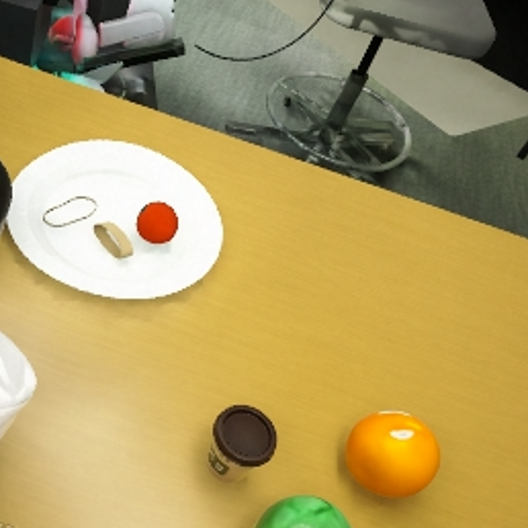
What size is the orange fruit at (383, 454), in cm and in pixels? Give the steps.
Actual size ≈ 7.5 cm
Endpoints: (346, 454), (440, 454)
Size in the image = 440 - 346 = 94 px
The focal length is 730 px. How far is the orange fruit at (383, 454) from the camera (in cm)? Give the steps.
Depth = focal length * actual size / size in the image = 730 * 7.5 / 94 = 58.2 cm
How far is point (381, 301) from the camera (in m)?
0.786
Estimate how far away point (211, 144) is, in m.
0.910
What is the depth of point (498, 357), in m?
0.769
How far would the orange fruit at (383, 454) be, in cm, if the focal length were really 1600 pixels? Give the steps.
Depth = focal length * actual size / size in the image = 1600 * 7.5 / 94 = 127.7 cm
